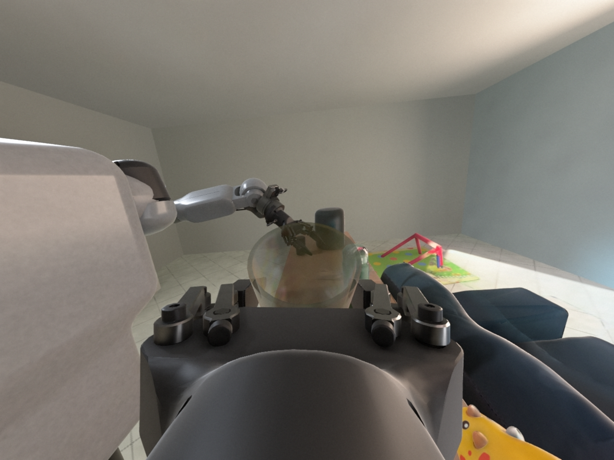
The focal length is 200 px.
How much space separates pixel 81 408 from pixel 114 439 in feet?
0.234

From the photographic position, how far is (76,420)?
211 millimetres

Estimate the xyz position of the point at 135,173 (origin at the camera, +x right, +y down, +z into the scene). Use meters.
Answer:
(-0.279, -0.092, 0.322)

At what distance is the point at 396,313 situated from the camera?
0.063 metres

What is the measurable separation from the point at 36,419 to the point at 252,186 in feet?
1.773

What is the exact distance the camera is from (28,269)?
0.560 feet

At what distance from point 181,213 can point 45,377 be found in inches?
19.07

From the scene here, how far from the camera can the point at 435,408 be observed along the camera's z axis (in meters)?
0.043

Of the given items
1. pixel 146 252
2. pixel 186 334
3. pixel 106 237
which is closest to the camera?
pixel 186 334

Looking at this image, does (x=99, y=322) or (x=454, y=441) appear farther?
(x=99, y=322)

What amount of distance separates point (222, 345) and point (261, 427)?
0.135 ft

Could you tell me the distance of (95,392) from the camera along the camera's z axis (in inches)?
8.98

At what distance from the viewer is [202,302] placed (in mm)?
91

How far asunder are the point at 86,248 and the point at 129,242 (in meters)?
0.045

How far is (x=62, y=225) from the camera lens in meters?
0.193

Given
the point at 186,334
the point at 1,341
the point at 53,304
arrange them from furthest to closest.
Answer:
the point at 53,304
the point at 1,341
the point at 186,334

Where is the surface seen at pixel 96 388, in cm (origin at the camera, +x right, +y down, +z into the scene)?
(-24.4, 18.4, 22.9)

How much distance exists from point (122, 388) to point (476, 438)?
0.414 metres

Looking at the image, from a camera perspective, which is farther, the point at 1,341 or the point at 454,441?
the point at 1,341

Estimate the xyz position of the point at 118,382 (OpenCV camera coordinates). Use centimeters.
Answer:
(-24.0, 19.4, 25.2)

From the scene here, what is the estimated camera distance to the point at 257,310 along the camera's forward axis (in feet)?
0.262

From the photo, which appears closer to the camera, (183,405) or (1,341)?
(183,405)

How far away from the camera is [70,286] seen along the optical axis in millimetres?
197
